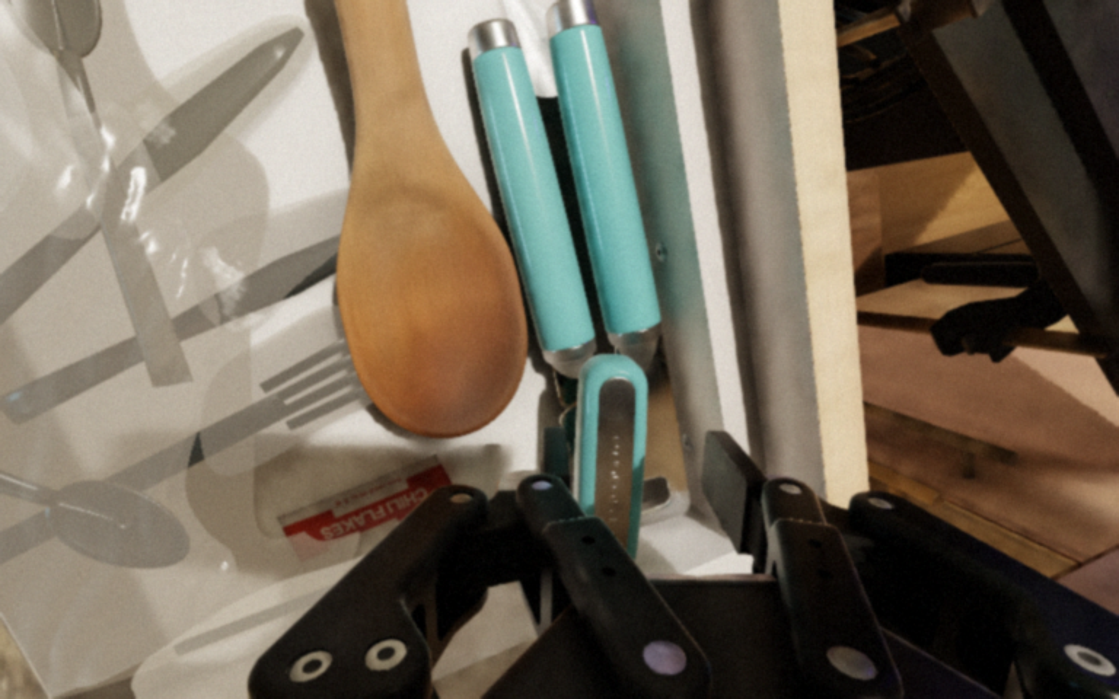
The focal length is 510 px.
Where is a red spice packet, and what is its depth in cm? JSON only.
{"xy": [398, 494], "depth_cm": 21.3}
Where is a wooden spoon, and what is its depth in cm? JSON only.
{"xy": [423, 290], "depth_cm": 19.4}
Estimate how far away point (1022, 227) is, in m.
0.29
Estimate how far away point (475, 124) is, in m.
0.20
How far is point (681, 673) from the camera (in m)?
0.07
